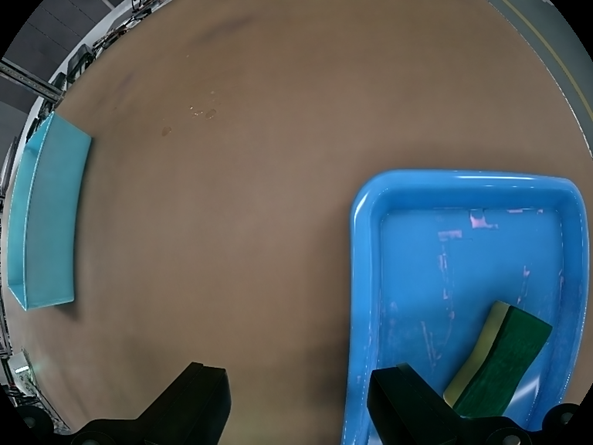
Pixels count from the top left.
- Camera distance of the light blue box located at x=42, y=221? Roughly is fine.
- 8 in
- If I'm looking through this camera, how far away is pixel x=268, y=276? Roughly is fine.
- 8 in
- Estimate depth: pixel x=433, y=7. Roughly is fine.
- 8 in
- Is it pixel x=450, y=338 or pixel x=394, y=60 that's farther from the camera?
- pixel x=394, y=60
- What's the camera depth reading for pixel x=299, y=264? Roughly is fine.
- 7 in
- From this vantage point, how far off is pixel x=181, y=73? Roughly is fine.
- 10 in
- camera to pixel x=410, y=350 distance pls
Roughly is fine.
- 6 in
